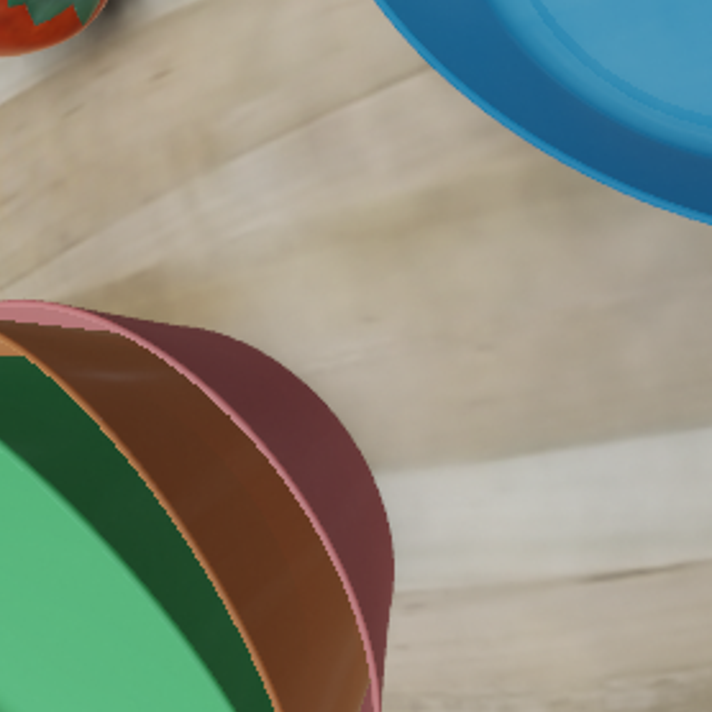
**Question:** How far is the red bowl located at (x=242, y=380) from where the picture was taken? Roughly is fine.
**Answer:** about 4 inches

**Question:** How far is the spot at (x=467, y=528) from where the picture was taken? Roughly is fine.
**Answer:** about 5 inches

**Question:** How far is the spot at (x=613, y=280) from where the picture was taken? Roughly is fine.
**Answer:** about 5 inches

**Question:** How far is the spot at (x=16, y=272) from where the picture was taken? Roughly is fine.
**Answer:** about 7 inches

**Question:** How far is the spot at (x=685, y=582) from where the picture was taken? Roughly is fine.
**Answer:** about 5 inches

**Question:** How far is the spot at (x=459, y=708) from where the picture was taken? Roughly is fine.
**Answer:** about 6 inches

